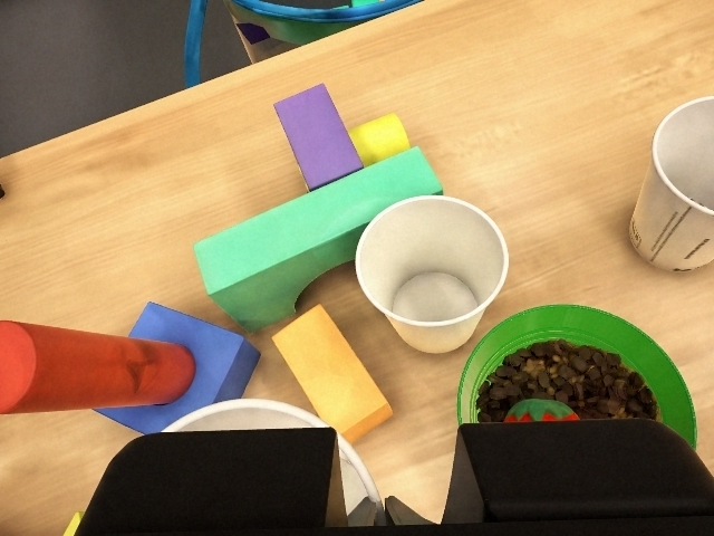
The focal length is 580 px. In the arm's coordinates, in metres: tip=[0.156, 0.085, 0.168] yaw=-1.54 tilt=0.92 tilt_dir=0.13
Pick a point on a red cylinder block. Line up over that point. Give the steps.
Red cylinder block: at (88, 376)
Spot straight below the gripper: (419, 520)
Gap right in the picture ≈ -0.135 m
Gap up in the picture ≈ 0.060 m
Picture right, in the arm's axes = (cos(yaw), sin(yaw)) = (cos(-1.54), sin(-1.54)) = (0.031, -1.000)
Picture up, in the arm's axes = (-sin(yaw), cos(yaw)) = (1.000, 0.031)
Move = gap right · picture right + gap up · picture up = -0.135 · (0.031, -1.000) + 0.060 · (1.000, 0.031) = (0.056, 0.137) m
New position = tip + move = (0.156, 0.085) + (0.056, 0.137) = (0.212, 0.222) m
Length of the move = √(0.056² + 0.137²) = 0.148 m
Lined up before moving (within 0.02 m)? 0.148 ≥ 0.02, so no
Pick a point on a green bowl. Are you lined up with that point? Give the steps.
Green bowl: at (513, 333)
Spot straight below the gripper: (419, 520)
Gap right in the picture ≈ 0.064 m
Gap up in the picture ≈ 0.099 m
Picture right, in the arm's axes = (cos(yaw), sin(yaw)) = (cos(-1.54), sin(-1.54)) = (0.031, -1.000)
Picture up, in the arm's axes = (-sin(yaw), cos(yaw)) = (1.000, 0.031)
Move = gap right · picture right + gap up · picture up = 0.064 · (0.031, -1.000) + 0.099 · (1.000, 0.031) = (0.101, -0.061) m
New position = tip + move = (0.156, 0.085) + (0.101, -0.061) = (0.257, 0.024) m
Length of the move = √(0.101² + (-0.061)²) = 0.118 m
Lined up (within 0.02 m)? 0.118 ≥ 0.02, so no
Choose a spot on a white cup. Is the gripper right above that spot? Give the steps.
White cup: at (424, 283)
Spot straight below the gripper: (419, 520)
Gap right in the picture ≈ 0.015 m
Gap up in the picture ≈ 0.147 m
Picture right, in the arm's axes = (cos(yaw), sin(yaw)) = (cos(-1.54), sin(-1.54)) = (0.031, -1.000)
Picture up, in the arm's axes = (-sin(yaw), cos(yaw)) = (1.000, 0.031)
Move = gap right · picture right + gap up · picture up = 0.015 · (0.031, -1.000) + 0.147 · (1.000, 0.031) = (0.147, -0.010) m
New position = tip + move = (0.156, 0.085) + (0.147, -0.010) = (0.303, 0.075) m
Length of the move = √(0.147² + (-0.010)²) = 0.147 m
Lined up (within 0.02 m)? 0.147 ≥ 0.02, so no
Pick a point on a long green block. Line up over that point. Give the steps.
Long green block: at (254, 293)
Spot straight below the gripper: (419, 520)
Gap right in the picture ≈ -0.089 m
Gap up in the picture ≈ 0.130 m
Picture right, in the arm's axes = (cos(yaw), sin(yaw)) = (cos(-1.54), sin(-1.54)) = (0.031, -1.000)
Picture up, in the arm's axes = (-sin(yaw), cos(yaw)) = (1.000, 0.031)
Move = gap right · picture right + gap up · picture up = -0.089 · (0.031, -1.000) + 0.130 · (1.000, 0.031) = (0.127, 0.093) m
New position = tip + move = (0.156, 0.085) + (0.127, 0.093) = (0.283, 0.178) m
Length of the move = √(0.127² + 0.093²) = 0.157 m
Lined up before moving (within 0.02 m)? 0.157 ≥ 0.02, so no
